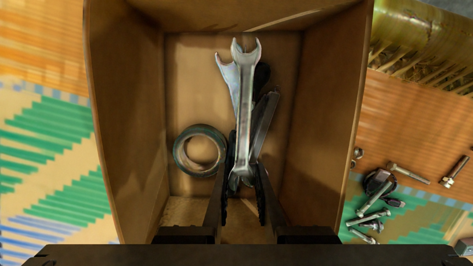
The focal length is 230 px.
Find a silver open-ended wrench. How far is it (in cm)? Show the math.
Location: (246, 82)
Opposite edges: (243, 176), (245, 53)
Span in pixels = √((245 − 243)² + (176 − 53)²) = 123 px
Real span ≈ 9.7 cm
Distance from the camera = focal length × real span ÷ span in pixels = 230 × 9.7 ÷ 123 = 18.1 cm
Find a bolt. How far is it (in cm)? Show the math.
Location: (451, 177)
Opposite edges: (449, 178), (467, 156)
Span in pixels = √((467 − 449)² + (178 − 156)²) = 28 px
Real span ≈ 3.0 cm
Distance from the camera = focal length × real span ÷ span in pixels = 230 × 3.0 ÷ 28 = 24.6 cm
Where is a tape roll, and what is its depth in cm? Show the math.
Location: (218, 140)
Opposite edges: (184, 172), (216, 128)
Span in pixels = √((216 − 184)² + (172 − 128)²) = 54 px
Real span ≈ 5.3 cm
Distance from the camera = focal length × real span ÷ span in pixels = 230 × 5.3 ÷ 54 = 22.6 cm
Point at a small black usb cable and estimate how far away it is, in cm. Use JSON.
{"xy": [368, 181], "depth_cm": 26.2}
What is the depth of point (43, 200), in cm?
27.7
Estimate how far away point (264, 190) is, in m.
0.15
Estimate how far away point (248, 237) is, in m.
0.20
